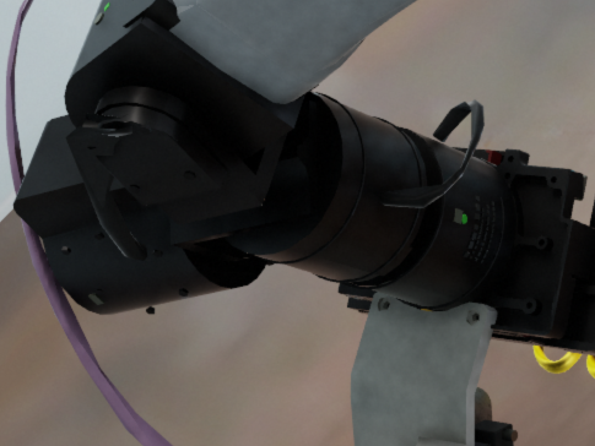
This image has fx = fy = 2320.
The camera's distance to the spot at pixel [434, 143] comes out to 31.5 inches.
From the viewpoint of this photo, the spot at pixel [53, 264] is 32.0 inches away.
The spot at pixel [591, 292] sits 32.0 inches from the camera.
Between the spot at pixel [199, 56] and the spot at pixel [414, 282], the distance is 5.8 inches.
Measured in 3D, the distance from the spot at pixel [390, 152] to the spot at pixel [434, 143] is 1.5 inches.
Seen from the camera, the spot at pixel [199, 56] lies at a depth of 27.1 inches.
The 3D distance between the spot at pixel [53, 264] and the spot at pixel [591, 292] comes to 7.4 inches.
